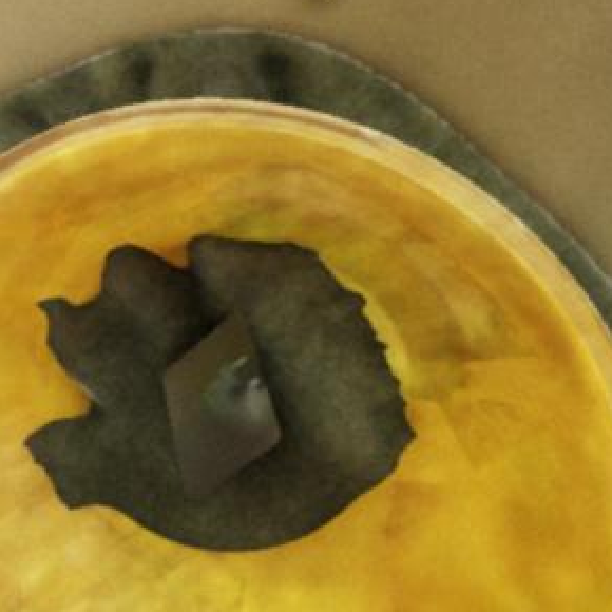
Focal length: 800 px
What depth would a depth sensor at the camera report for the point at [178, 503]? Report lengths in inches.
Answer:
The depth is 15.7 inches.
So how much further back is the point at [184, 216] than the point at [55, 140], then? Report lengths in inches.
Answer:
Something like 4.3 inches.
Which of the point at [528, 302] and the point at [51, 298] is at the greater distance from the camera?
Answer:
The point at [51, 298], I'd say.
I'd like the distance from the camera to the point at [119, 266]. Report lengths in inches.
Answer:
14.1 inches, roughly.
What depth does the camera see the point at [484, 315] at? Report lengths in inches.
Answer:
Estimated at 13.1 inches.
